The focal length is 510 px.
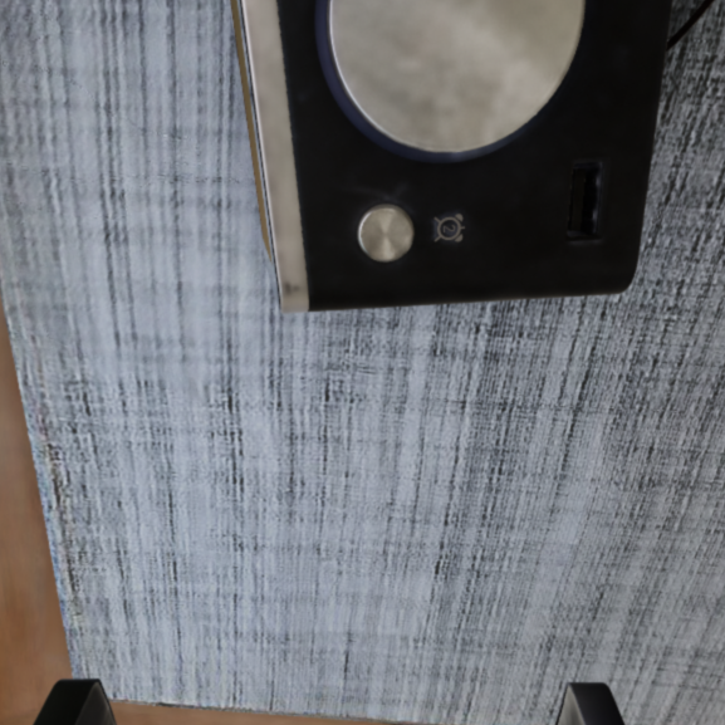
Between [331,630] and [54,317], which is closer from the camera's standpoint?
[54,317]

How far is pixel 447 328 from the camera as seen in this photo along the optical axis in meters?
0.171

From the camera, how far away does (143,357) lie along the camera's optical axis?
17.5cm

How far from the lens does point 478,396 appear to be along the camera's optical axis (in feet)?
0.595

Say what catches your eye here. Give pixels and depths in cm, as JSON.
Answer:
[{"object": "power cord", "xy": [679, 38], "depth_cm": 13.0}]

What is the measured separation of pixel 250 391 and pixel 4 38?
0.403 ft

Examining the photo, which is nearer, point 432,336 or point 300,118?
point 300,118

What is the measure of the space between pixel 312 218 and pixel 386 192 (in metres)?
0.014

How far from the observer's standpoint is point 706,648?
0.226m

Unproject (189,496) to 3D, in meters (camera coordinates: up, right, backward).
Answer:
(-0.051, -0.067, -0.198)

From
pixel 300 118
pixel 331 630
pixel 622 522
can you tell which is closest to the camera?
pixel 300 118

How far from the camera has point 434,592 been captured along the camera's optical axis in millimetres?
218

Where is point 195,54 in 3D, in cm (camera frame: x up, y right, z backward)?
(8.5, -4.6, -13.8)

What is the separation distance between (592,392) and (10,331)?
20.0 cm

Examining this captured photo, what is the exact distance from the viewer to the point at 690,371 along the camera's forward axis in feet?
0.579

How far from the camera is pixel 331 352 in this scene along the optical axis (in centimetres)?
17.4

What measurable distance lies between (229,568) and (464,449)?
108 millimetres

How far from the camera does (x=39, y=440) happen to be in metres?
0.186
